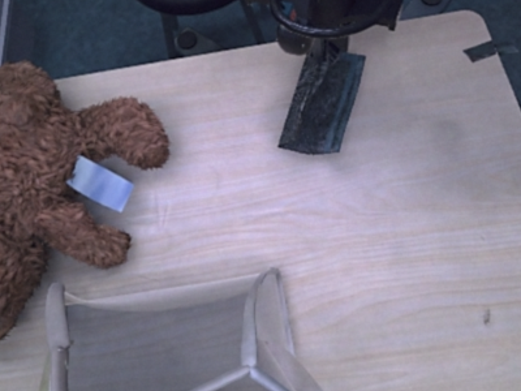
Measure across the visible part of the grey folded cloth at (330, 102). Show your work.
Physical size ≈ 7.6 cm
Edges: (294, 91), (352, 109)
Apparent size = √((352 - 294)² + (109 - 91)²) = 61 px
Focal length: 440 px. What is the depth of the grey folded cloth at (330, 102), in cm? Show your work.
Distance = focal length × physical size / apparent size = 440 × 7.6 / 61 = 54.8 cm
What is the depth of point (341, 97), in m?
0.548
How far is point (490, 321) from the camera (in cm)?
43.9
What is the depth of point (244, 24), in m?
1.390
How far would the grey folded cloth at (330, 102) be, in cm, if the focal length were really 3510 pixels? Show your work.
Distance = focal length × physical size / apparent size = 3510 × 7.6 / 61 = 437.3 cm
